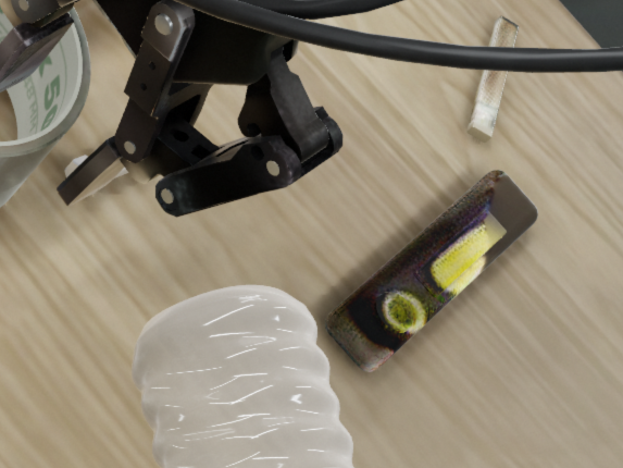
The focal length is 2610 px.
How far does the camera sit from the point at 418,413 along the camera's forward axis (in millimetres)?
913

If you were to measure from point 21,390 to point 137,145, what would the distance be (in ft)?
0.33

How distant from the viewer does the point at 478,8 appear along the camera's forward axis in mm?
1028

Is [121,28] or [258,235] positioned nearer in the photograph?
[121,28]

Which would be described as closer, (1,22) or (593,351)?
(1,22)

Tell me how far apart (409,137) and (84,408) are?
7.68 inches

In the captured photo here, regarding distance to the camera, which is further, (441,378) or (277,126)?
(441,378)

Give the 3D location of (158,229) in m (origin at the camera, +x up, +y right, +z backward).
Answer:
(0.002, -0.052, -0.893)

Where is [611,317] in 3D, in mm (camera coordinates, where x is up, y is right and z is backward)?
(-31, 113, -983)

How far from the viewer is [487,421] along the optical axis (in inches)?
36.50

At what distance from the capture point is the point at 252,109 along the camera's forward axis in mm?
748

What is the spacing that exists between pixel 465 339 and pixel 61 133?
0.620 ft

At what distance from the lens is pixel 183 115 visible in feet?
2.61

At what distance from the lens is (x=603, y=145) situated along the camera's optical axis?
1.03 meters

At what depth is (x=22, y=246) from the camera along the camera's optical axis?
86.1cm

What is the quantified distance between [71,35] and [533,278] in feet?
0.71

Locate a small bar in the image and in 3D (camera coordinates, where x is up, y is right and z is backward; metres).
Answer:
(483, 100), at (0.051, 0.065, -0.996)

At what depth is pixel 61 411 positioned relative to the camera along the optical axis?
837 mm
